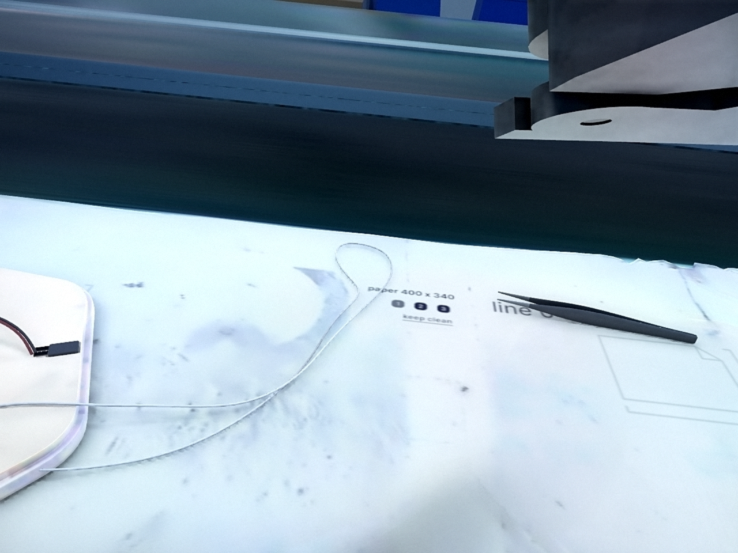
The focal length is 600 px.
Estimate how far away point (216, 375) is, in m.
0.32
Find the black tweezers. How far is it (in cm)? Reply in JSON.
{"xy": [579, 313], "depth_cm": 38.5}
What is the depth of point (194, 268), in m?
0.41
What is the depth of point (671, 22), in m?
0.04
